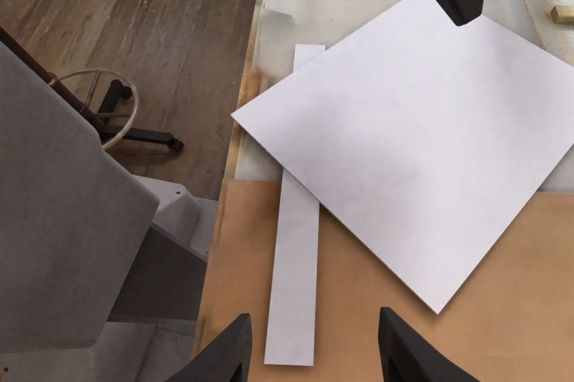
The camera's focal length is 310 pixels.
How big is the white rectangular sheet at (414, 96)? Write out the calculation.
True size ≈ 17.5 cm
Edge pixels: (350, 34), (525, 203)
Size in the image = sqrt((525 - 350)^2 + (203 - 34)^2) = 243 px
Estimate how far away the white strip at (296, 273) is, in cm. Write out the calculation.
True size ≈ 9.4 cm
Edge pixels: (288, 364), (305, 188)
Size in the image = sqrt((305 - 288)^2 + (364 - 188)^2) = 177 px
Depth = focal length * true size / size in the image = 310 * 9.4 / 177 = 16.5 cm
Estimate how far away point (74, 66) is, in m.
1.430
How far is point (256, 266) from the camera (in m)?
0.175
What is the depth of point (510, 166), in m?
0.201
